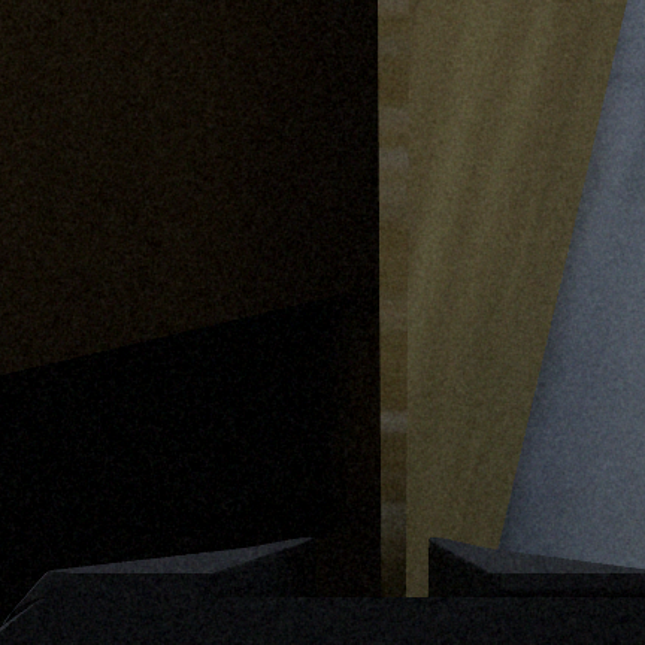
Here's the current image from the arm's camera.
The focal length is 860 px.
> fingertips—point column 423, row 14 distance?
12.5 inches
